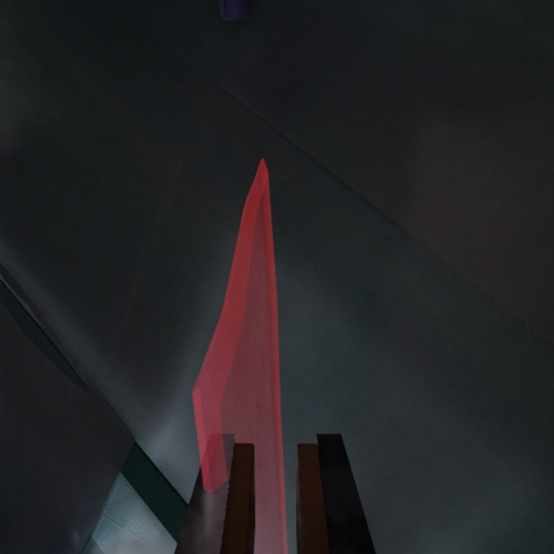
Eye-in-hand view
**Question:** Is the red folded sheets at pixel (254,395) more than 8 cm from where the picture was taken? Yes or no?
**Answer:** Yes

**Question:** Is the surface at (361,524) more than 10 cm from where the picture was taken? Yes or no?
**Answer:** No

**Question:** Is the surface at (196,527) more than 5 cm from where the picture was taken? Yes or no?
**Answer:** Yes

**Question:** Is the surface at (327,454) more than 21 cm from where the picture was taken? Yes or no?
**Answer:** No

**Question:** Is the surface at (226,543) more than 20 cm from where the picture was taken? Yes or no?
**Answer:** No

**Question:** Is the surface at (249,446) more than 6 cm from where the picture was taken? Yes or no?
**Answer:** Yes

